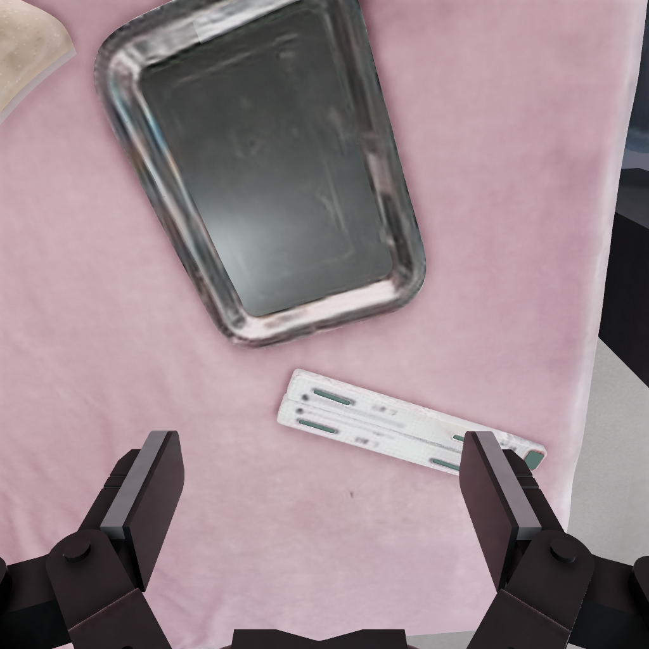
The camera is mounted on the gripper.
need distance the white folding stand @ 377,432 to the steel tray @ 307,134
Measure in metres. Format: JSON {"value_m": 0.285}
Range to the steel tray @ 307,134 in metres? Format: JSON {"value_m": 0.350}
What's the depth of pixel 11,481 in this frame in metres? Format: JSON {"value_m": 0.533}
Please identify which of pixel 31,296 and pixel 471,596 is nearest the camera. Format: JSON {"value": "pixel 31,296"}
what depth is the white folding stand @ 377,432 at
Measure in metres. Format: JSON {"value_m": 0.472}
